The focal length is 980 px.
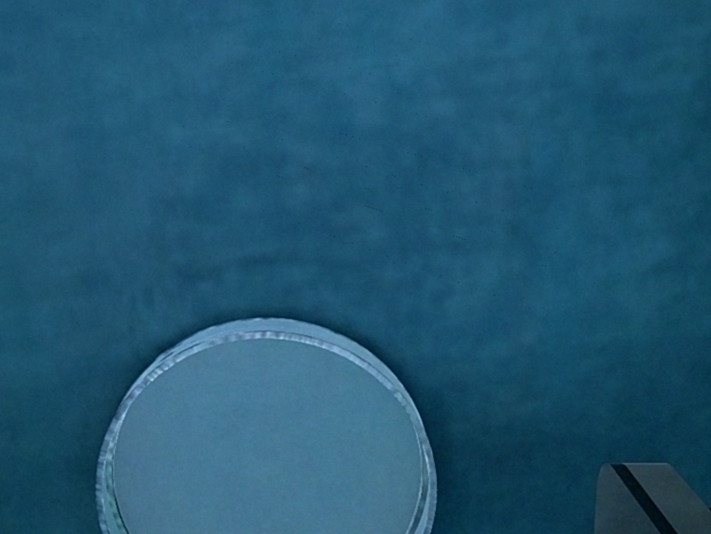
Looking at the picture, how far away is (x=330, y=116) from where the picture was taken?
0.168 metres

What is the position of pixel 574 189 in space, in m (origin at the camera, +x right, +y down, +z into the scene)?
(0.039, -0.014, 0.174)

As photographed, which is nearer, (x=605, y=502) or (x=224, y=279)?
(x=605, y=502)

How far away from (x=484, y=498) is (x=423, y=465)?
0.014 meters

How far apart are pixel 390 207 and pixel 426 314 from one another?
0.82 inches

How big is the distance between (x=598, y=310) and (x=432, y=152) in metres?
0.042

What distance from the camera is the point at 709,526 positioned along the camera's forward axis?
96 mm

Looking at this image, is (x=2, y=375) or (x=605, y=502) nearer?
(x=605, y=502)

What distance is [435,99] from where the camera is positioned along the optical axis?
0.554 feet

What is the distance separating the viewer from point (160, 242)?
17.2 centimetres

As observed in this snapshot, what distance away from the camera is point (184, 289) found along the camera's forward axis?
6.85 inches

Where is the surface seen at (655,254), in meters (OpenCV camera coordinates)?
(0.054, -0.002, 0.178)

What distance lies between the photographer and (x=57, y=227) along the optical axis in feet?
0.558

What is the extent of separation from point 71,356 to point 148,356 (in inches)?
0.55

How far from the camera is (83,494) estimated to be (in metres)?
0.182

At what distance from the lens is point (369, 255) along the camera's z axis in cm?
17.5

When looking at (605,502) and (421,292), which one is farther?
(421,292)
